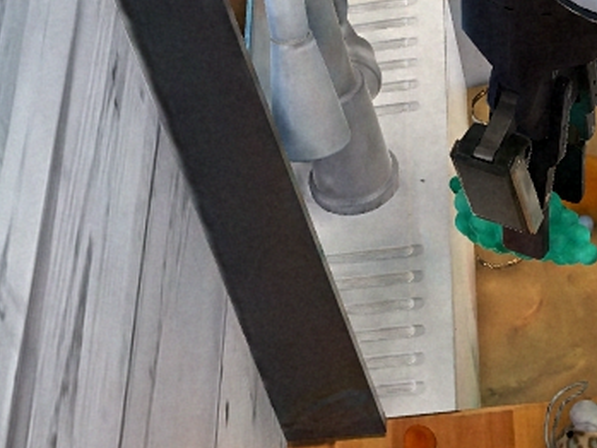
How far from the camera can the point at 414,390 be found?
3.224 feet

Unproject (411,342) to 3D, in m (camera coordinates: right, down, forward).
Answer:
(0.057, 0.060, 1.004)

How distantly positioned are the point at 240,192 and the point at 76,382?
20.1 centimetres

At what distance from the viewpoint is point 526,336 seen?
1.121 meters

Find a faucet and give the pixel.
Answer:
[301,14]

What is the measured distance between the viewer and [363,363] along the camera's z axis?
0.936 m

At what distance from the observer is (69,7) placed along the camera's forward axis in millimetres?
708

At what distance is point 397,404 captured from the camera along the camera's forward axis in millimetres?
979

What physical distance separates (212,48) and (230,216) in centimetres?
9.9

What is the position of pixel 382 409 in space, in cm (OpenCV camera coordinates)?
(4.1, 9.0, 96.6)

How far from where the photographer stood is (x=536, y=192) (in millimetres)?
899

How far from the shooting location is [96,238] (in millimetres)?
706

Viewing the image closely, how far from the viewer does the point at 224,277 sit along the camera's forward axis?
0.888 metres
